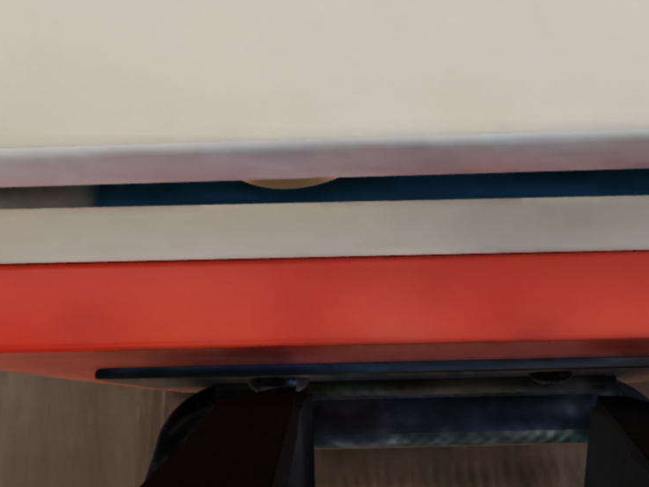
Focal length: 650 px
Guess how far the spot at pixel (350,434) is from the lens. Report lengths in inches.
4.0
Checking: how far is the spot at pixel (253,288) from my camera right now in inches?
2.7
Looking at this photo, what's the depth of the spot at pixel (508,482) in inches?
5.6
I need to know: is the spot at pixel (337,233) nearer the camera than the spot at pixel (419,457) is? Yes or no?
Yes
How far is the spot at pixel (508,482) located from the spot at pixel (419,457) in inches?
0.8
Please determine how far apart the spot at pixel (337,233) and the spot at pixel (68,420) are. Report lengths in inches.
4.4
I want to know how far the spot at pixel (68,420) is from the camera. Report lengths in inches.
6.2
